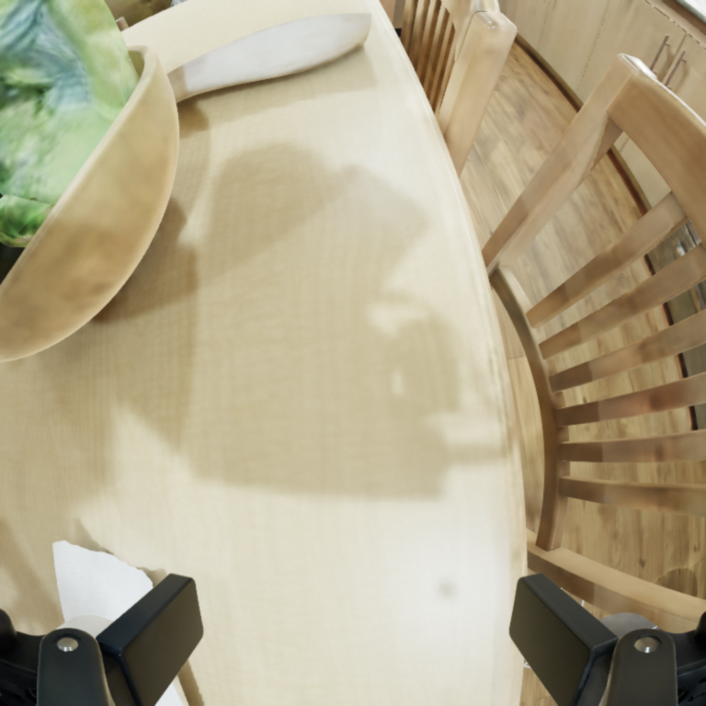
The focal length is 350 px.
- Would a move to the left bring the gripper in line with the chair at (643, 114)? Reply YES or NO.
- NO
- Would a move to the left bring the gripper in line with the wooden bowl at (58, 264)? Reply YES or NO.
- YES
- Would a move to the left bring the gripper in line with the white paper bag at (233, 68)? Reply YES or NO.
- YES
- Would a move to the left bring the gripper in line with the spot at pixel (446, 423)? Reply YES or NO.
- NO
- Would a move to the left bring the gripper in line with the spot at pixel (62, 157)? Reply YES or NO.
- YES
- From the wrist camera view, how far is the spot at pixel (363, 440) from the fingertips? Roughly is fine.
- About 5 inches from the spot at pixel (363, 440).
